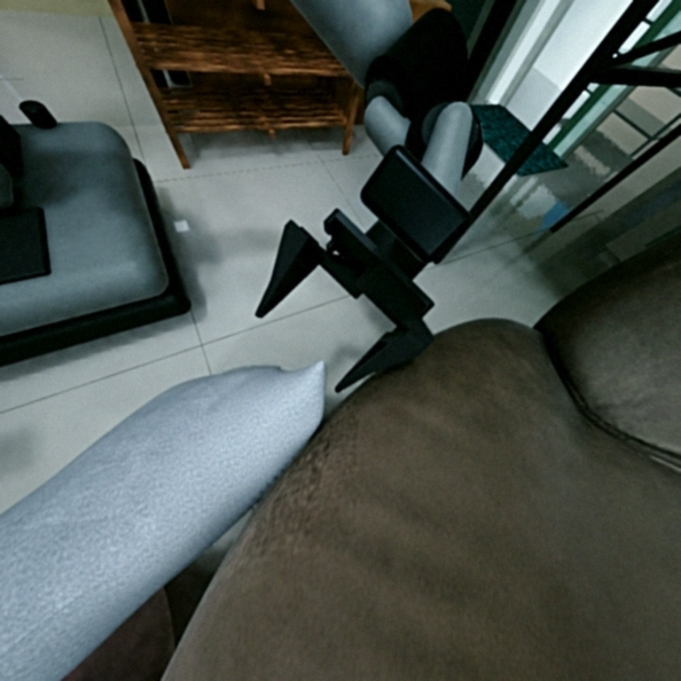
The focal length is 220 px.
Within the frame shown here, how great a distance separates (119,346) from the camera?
1.675 feet

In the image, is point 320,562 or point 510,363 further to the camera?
point 510,363

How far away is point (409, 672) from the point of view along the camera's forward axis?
95 millimetres

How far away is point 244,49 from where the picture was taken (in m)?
0.666

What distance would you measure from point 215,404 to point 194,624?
12.0 centimetres

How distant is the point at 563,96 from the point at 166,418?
2.511 ft

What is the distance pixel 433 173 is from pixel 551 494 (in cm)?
23.6

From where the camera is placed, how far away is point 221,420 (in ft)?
0.512

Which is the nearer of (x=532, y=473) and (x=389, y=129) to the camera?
(x=532, y=473)

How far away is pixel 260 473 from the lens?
0.154m

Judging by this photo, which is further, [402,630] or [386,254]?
[386,254]

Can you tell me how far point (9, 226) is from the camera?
363mm

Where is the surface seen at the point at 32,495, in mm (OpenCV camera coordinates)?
(-211, 106, 151)

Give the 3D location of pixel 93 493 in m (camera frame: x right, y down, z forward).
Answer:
(-0.153, 0.095, 0.137)

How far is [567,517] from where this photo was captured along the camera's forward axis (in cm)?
15.0

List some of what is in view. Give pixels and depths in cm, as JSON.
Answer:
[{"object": "grey pillow", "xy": [213, 451], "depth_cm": 14.4}]

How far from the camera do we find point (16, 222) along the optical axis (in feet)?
1.205

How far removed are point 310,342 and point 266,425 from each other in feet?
1.468
